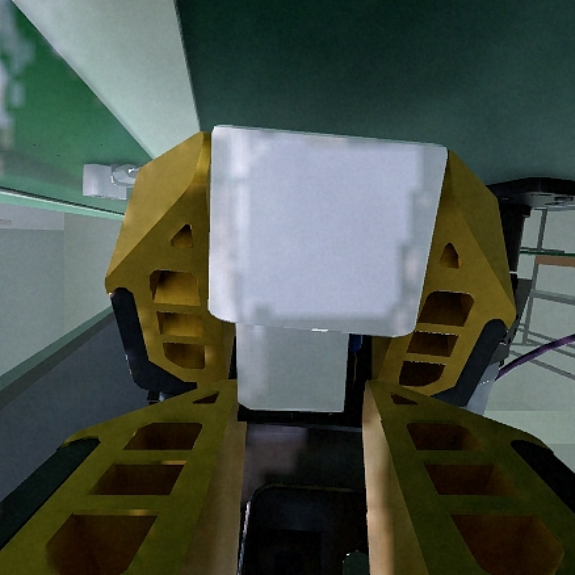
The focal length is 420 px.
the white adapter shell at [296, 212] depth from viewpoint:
7cm.
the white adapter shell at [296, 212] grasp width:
4cm.
